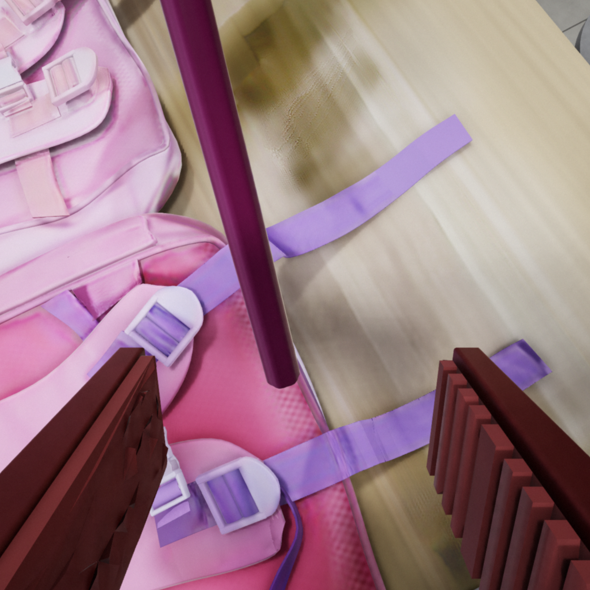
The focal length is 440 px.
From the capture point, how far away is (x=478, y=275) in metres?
0.30

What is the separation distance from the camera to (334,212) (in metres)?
0.30

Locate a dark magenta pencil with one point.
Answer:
[235,170]

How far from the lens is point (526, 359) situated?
273mm

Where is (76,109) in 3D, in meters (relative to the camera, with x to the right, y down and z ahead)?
(-0.152, -0.129, 0.309)

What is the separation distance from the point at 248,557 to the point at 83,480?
0.703 feet

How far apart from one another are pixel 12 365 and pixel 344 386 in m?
0.21

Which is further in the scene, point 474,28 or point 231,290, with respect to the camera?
point 474,28

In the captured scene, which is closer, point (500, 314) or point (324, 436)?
point (324, 436)

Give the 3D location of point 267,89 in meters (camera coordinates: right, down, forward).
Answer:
(-0.022, -0.163, 0.352)

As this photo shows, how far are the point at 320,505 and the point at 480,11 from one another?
0.38m

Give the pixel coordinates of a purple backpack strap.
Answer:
(300,480)

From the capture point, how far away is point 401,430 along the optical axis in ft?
0.88

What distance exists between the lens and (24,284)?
0.875 feet

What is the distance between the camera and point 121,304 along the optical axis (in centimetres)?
25.1

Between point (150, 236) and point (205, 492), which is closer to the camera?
point (205, 492)

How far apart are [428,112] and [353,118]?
0.06m

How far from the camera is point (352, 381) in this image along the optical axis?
0.29 meters

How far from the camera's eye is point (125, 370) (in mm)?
63
